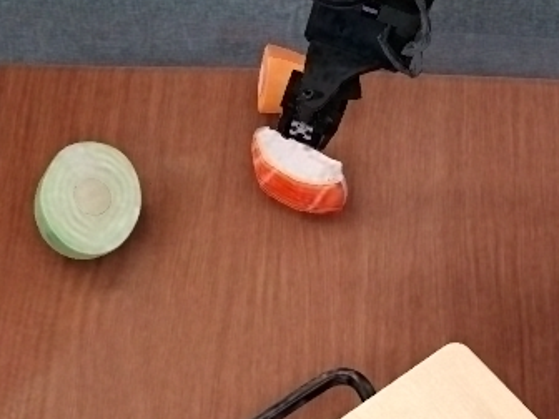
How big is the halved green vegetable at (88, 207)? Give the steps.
Actual span ≈ 6.1 cm
Endpoints: (88, 141), (88, 258)
Span in the image = 258 − 141 = 117 px
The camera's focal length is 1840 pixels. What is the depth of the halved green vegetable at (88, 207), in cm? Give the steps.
Depth = focal length × actual span / span in the image = 1840 × 6.1 / 117 = 95.9 cm
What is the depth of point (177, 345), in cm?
91.0
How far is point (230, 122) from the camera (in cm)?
98.2
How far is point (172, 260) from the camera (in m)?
0.94
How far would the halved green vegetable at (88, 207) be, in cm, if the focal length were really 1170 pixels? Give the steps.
Depth = focal length × actual span / span in the image = 1170 × 6.1 / 117 = 61.0 cm
